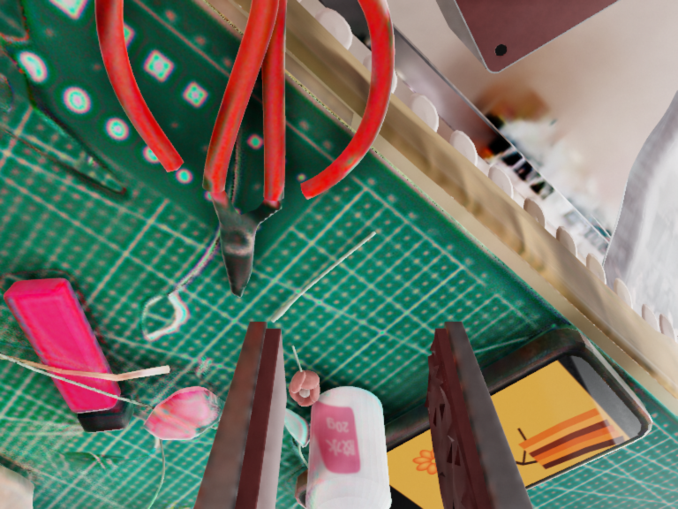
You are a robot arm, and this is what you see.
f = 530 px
- What's the camera depth reading for the pink rectangular block at (44, 324)? Tell me briefly.
- 8.1 in or so.
- What's the camera depth reading for the pink flower bud at (305, 389)? Tell me briefly.
- 8.9 in or so.
- What's the camera depth reading for the surface at (575, 427)? Tell me briefly.
- 9.2 in or so.
- What's the camera depth reading for the surface at (85, 406)? Tell me briefly.
- 9.1 in or so.
- What's the camera depth reading for the thin pale strip at (143, 372)? Tell me briefly.
- 8.8 in or so.
- What's the camera depth reading for the surface at (84, 315)? Tell me briefly.
- 8.4 in or so.
- Please compute the straight-line distance between the pink rectangular block at (44, 324) and the pink flower bud at (305, 389). Tell me briefly.
- Just about 4.2 in.
- What's the range from the camera to the surface at (112, 18)? Tell me briefly.
- About 5.5 in.
